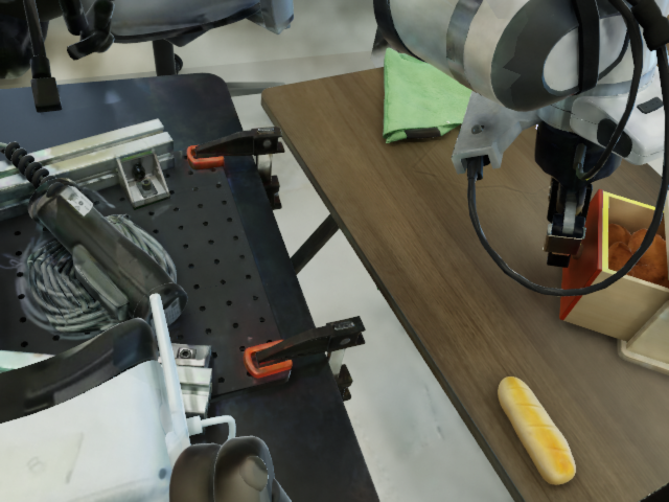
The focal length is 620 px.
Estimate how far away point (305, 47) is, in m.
2.164
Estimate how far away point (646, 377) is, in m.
0.624
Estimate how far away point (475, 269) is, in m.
0.683
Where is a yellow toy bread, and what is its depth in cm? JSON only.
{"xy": [544, 436], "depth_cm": 54.1}
